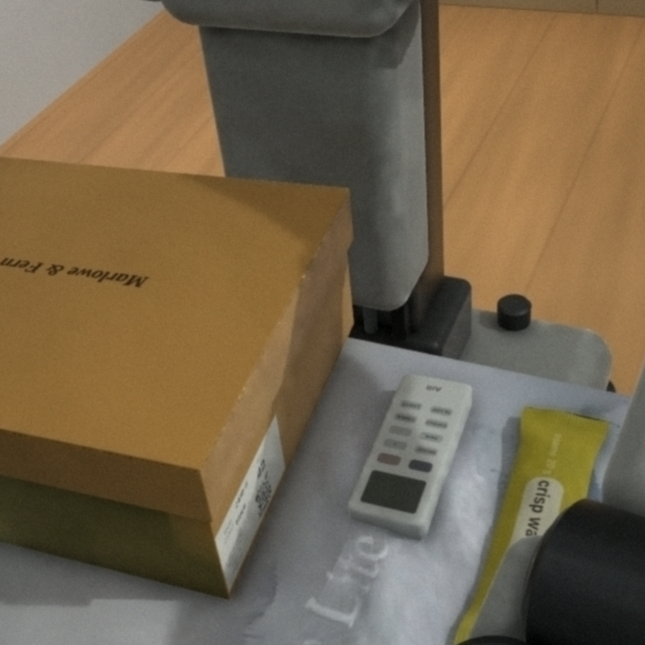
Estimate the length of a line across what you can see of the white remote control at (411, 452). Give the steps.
True size ~ 4.8 cm
Opposite edges: (375, 440), (449, 466)
Size in pixels = sqrt((449 - 375)**2 + (466 - 440)**2) = 78 px
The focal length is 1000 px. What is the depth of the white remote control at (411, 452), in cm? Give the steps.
Distance from the camera = focal length * true size / size in pixels = 1000 * 4.8 / 78 = 61.5 cm
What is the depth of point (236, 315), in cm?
57.7
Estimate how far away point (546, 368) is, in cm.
114.5
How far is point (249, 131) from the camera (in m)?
0.846
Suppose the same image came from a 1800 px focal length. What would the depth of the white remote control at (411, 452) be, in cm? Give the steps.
Distance from the camera = focal length * true size / size in pixels = 1800 * 4.8 / 78 = 110.8 cm
